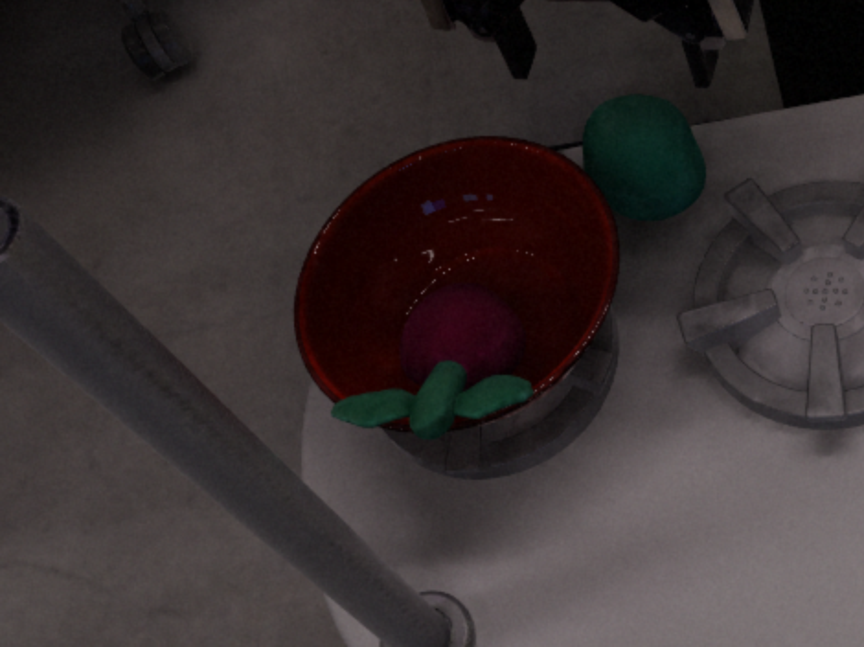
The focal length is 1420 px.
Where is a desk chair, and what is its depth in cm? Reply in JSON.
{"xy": [162, 45], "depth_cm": 149.5}
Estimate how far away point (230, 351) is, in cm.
131.3
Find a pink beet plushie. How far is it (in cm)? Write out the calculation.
Position in the image: (443, 357)
Edge pixels: (331, 408), (524, 327)
Size in the image = √((524 − 331)² + (408 − 327)²) = 209 px
Physical size ≈ 9.4 cm
Distance = focal length × physical size ÷ size in the image = 1420 × 9.4 ÷ 209 = 63.9 cm
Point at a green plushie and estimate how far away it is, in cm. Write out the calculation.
Position in the image: (646, 184)
Edge pixels: (606, 101), (681, 213)
Size in the image = √((681 − 606)² + (213 − 101)²) = 135 px
Physical size ≈ 6.9 cm
Distance = focal length × physical size ÷ size in the image = 1420 × 6.9 ÷ 135 = 72.6 cm
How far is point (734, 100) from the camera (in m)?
1.325
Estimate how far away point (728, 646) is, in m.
0.613
